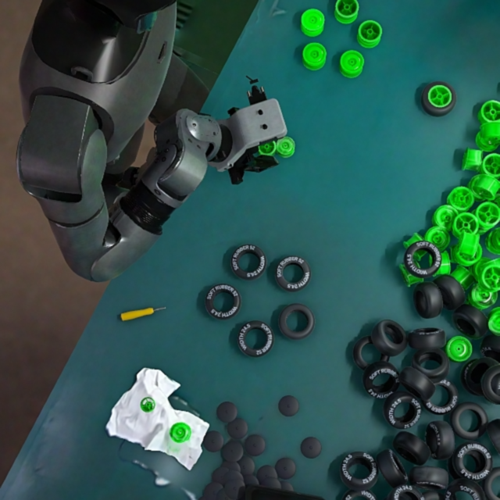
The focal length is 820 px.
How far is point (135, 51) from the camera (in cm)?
83.3
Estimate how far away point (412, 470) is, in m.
1.058
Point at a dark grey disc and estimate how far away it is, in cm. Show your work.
Position in the image: (236, 429)
Opposite edges: (226, 428), (247, 428)
Size in the image = 247 - 226 = 21 px
Physical size: about 2.8 cm
Depth = focal length * physical size / size in the image = 820 * 2.8 / 21 = 109.3 cm
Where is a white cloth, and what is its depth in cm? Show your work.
Position in the image: (128, 408)
Opposite edges: (120, 398), (205, 432)
Size in the image = sqrt((205 - 120)^2 + (432 - 398)^2) = 92 px
Physical size: about 12.6 cm
Depth = focal length * physical size / size in the image = 820 * 12.6 / 92 = 112.3 cm
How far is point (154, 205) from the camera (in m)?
0.957
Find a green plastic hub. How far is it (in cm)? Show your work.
Position in the image: (347, 68)
Opposite edges: (348, 77), (354, 50)
Size in the image = sqrt((354 - 348)^2 + (77 - 50)^2) = 28 px
Physical size: about 3.9 cm
Depth = focal length * physical size / size in the image = 820 * 3.9 / 28 = 114.2 cm
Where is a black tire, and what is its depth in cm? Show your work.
Position in the image: (388, 457)
Opposite edges: (381, 450), (400, 485)
Size in the image = sqrt((400 - 381)^2 + (485 - 450)^2) = 40 px
Physical size: about 4.9 cm
Depth = focal length * physical size / size in the image = 820 * 4.9 / 40 = 100.5 cm
